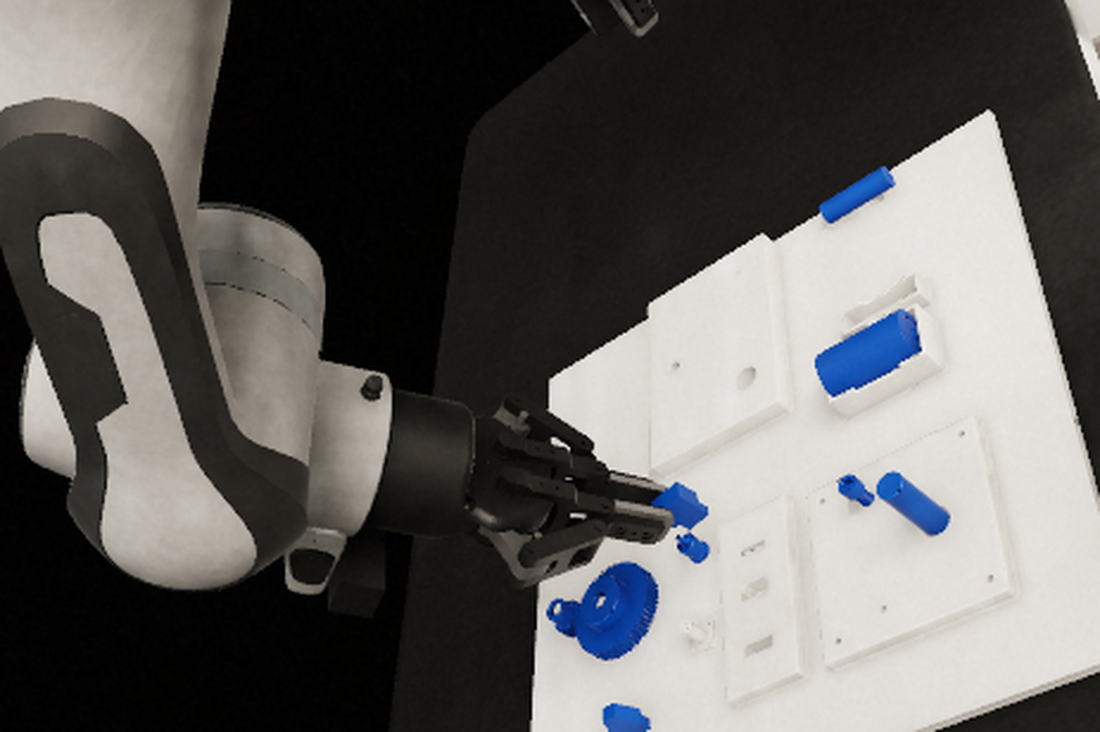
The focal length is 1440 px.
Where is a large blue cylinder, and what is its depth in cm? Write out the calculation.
Position in the image: (842, 362)
Opposite edges: (820, 381), (917, 328)
Size in the image = sqrt((917 - 820)^2 + (381 - 328)^2) = 111 px
Real size: about 6.3 cm
Depth = focal length * real size / size in the image = 1440 * 6.3 / 111 = 81.7 cm
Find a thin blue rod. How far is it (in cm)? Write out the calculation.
Position in the image: (830, 212)
Opposite edges: (822, 217), (890, 175)
Size in the image = sqrt((890 - 822)^2 + (217 - 175)^2) = 80 px
Real size: about 5.2 cm
Depth = focal length * real size / size in the image = 1440 * 5.2 / 80 = 93.6 cm
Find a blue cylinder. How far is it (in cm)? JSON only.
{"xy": [899, 495], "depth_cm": 72.3}
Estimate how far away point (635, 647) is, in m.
0.876
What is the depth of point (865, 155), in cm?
97.9
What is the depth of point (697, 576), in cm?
87.0
